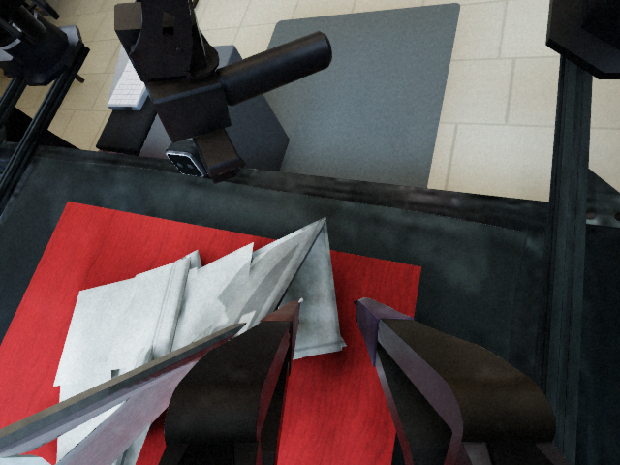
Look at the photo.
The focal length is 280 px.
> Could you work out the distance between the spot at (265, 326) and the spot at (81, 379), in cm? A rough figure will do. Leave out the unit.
24
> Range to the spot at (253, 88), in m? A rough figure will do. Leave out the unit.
0.22
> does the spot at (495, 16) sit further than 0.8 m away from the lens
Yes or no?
yes
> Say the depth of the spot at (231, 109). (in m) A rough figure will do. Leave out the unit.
0.90
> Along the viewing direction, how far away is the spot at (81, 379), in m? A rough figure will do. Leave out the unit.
0.23
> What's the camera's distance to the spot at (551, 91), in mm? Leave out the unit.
1049
